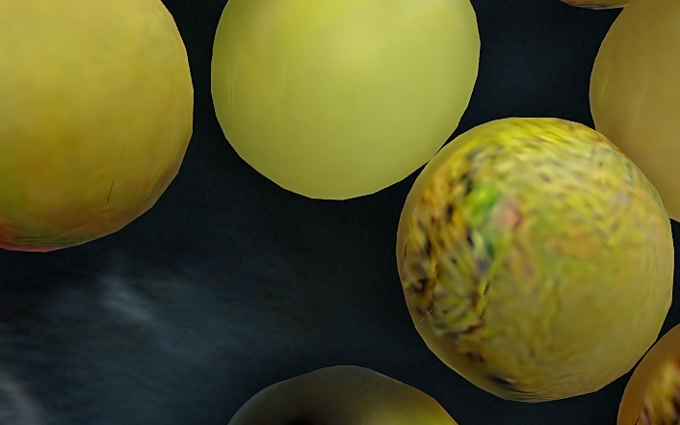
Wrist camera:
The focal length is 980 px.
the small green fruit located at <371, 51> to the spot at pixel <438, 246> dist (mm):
23
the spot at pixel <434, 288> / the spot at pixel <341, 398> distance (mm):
17
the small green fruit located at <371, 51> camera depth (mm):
102
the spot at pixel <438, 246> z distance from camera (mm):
109
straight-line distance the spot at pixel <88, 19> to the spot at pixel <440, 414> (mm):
55
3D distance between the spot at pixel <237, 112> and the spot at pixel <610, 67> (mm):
44
